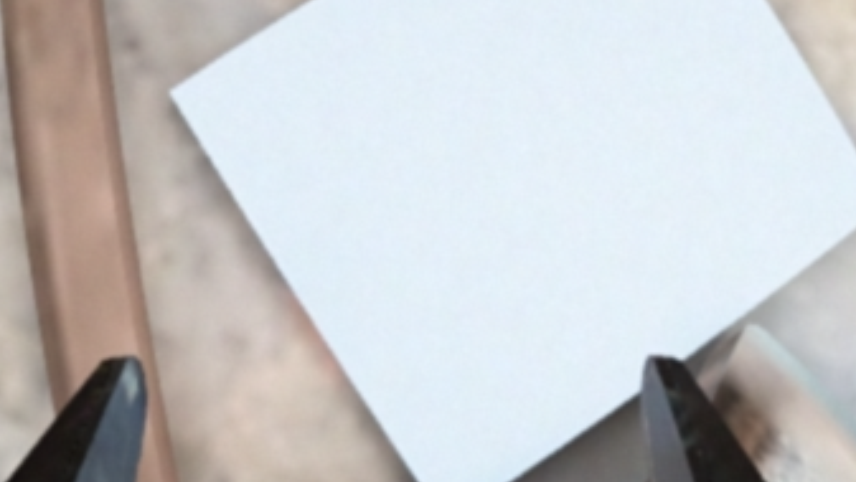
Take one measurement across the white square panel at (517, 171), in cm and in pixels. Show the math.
Physical size ~ 13.4 cm
Edge pixels: (305, 309), (771, 7)
Apparent size = sqrt((771 - 305)**2 + (309 - 7)**2) = 555 px
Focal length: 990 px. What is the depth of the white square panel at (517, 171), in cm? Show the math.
Depth = focal length * physical size / apparent size = 990 * 13.4 / 555 = 23.9 cm
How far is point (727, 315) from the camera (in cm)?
22.5
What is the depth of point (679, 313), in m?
0.23
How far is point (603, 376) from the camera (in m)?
0.22
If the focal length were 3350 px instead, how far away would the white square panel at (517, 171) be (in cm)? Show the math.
Depth = focal length * physical size / apparent size = 3350 * 13.4 / 555 = 80.9 cm
